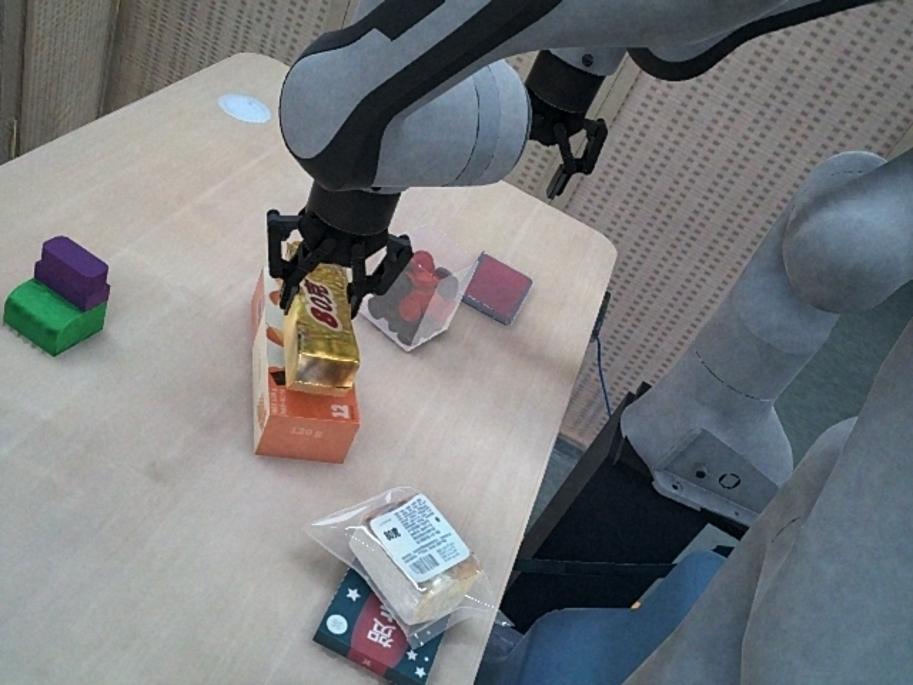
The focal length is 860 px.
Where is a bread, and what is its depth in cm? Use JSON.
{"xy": [410, 578], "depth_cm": 68.3}
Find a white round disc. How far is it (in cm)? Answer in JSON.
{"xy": [250, 104], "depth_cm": 127.4}
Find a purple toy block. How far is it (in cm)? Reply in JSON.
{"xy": [79, 274], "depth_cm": 77.4}
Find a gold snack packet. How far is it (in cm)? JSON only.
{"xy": [328, 361], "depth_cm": 75.3}
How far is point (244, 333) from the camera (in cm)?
91.2
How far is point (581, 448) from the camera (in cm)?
206.3
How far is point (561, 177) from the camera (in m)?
0.978
